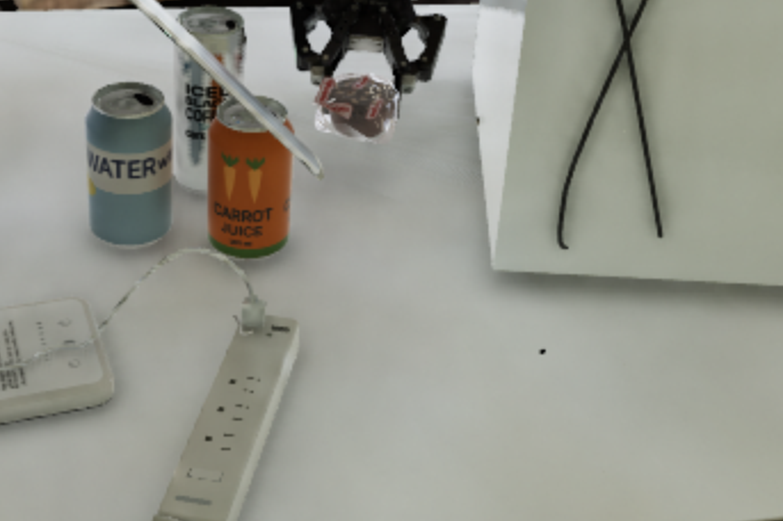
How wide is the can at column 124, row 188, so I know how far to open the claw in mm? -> 65
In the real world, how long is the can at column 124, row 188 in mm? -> 130
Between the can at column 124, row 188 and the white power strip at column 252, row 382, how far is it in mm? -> 216
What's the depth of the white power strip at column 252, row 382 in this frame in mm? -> 927
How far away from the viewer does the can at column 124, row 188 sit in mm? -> 1059
